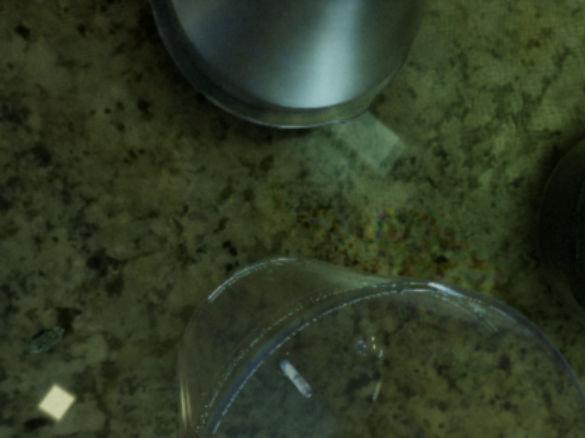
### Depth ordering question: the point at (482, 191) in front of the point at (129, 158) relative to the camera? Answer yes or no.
no

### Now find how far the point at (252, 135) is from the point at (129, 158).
6.9 centimetres

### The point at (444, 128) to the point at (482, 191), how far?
4.6 centimetres

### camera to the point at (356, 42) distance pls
16.4 centimetres

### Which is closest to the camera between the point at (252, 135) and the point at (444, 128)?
the point at (252, 135)

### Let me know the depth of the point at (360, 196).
24.0 centimetres

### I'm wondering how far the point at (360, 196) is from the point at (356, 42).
9.7 centimetres

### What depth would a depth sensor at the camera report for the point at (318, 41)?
15.6 centimetres

